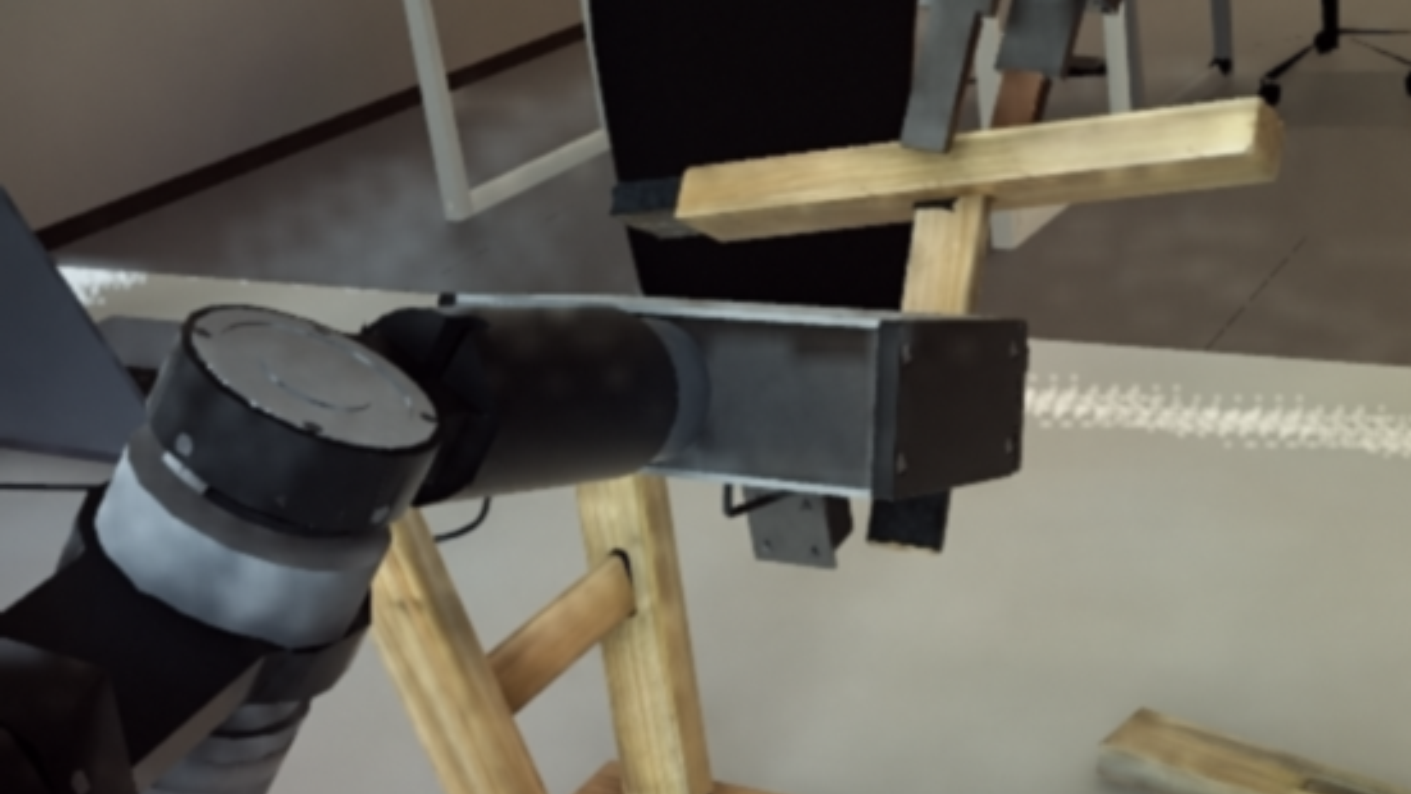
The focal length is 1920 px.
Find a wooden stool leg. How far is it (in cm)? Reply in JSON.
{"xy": [1225, 144], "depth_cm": 59.9}
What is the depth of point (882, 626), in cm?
100.5
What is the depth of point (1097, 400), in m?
1.253
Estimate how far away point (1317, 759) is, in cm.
84.5
